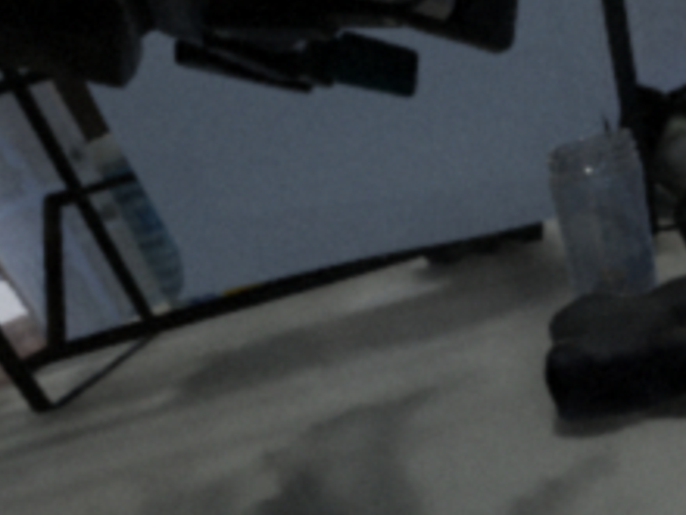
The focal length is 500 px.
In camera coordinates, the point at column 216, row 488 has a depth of 256 millimetres.
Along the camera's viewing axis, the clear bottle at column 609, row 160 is 218 millimetres out.
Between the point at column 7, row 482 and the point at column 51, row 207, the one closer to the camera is the point at column 7, row 482.
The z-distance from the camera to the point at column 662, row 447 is 149 millimetres.
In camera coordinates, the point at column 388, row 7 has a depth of 152 millimetres.
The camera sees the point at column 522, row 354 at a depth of 258 millimetres.
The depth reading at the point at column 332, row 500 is 207 millimetres.
